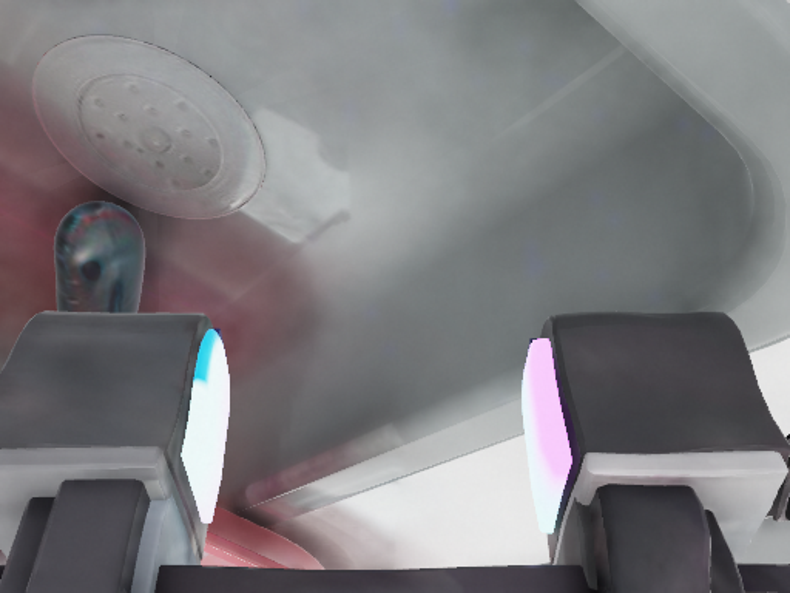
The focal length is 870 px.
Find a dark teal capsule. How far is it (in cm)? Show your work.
Location: (111, 258)
Edge pixels: (54, 257), (144, 257)
Apparent size = 144 − 54 = 90 px
True size ≈ 2.4 cm
Depth = focal length × true size / apparent size = 870 × 2.4 / 90 = 23.2 cm
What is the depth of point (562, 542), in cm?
11.4
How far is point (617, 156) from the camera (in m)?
0.177
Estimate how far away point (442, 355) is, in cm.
19.8
